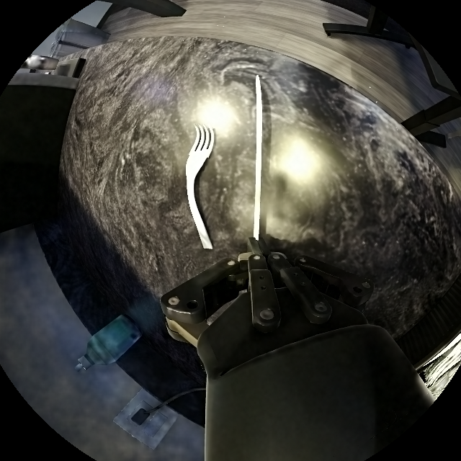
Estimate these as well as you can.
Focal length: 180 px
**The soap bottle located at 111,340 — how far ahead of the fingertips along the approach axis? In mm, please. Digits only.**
48

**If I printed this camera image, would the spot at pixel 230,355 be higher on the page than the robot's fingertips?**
no

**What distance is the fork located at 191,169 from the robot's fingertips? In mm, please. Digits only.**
105

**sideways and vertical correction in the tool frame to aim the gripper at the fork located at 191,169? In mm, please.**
left by 63; up by 70

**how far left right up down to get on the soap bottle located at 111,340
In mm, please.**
left by 283; down by 254

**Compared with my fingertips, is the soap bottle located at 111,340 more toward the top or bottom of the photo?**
bottom

